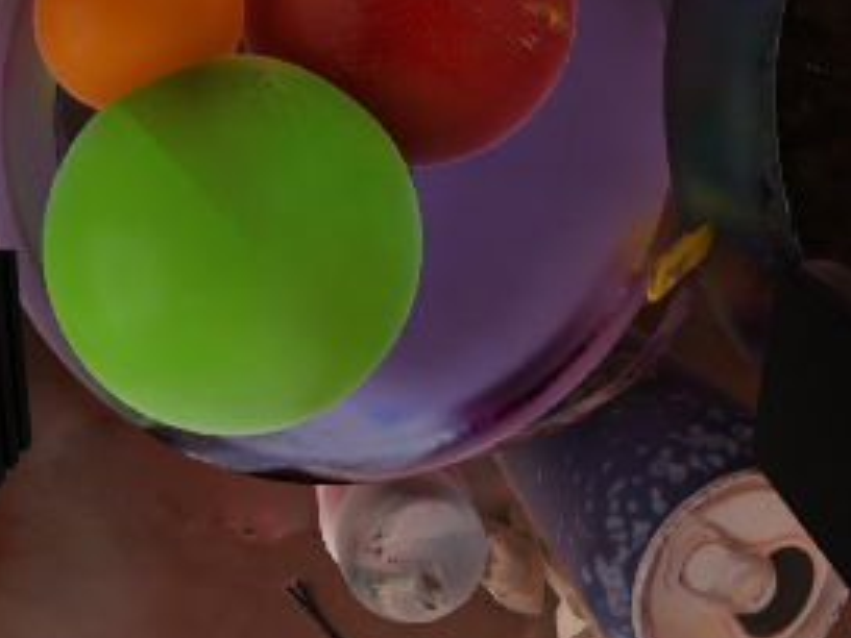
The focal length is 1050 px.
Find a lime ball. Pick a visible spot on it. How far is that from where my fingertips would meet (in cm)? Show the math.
Where the fingertips would meet: pixel (395, 320), depth ~ 11.1 cm
Lime ball: pixel (248, 289), depth ~ 16.2 cm
Forward = object depth - fingertip depth = 16.2 - 11.1 = 5.1 cm
Right of the fingertips ~ -2.2 cm
Down from the fingertips ~ -0.6 cm
Straight-line distance = sqrt(forward**2 + right**2 + down**2) = sqrt(5.1**2 + (-2.2)**2 + (-0.6)**2) = 5.6 cm
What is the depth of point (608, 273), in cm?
23.4
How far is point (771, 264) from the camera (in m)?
0.218
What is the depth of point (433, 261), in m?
0.295
